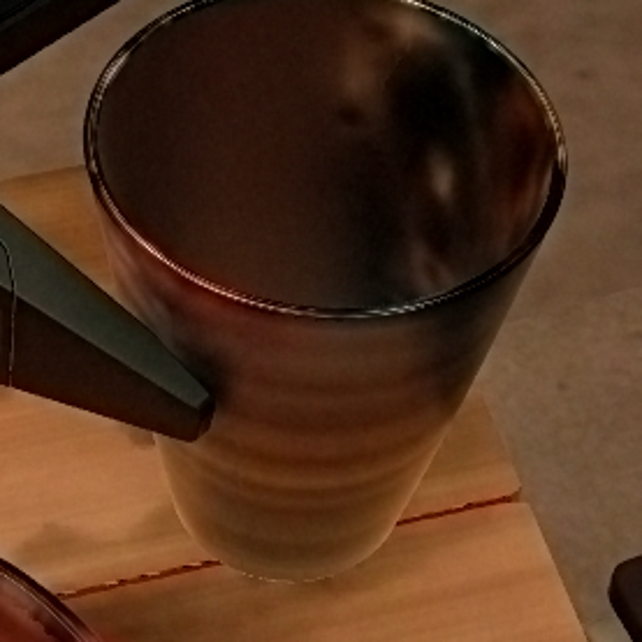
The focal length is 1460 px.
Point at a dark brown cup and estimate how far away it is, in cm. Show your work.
Position in the image: (337, 327)
Edge pixels: (86, 161), (484, 360)
Span in pixels = √((484 − 86)² + (360 − 161)²) = 445 px
Real span ≈ 6.9 cm
Distance = focal length × real span / span in pixels = 1460 × 6.9 / 445 = 22.6 cm
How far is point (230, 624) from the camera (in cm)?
31.6
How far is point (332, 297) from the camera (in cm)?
29.7
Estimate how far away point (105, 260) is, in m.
0.385
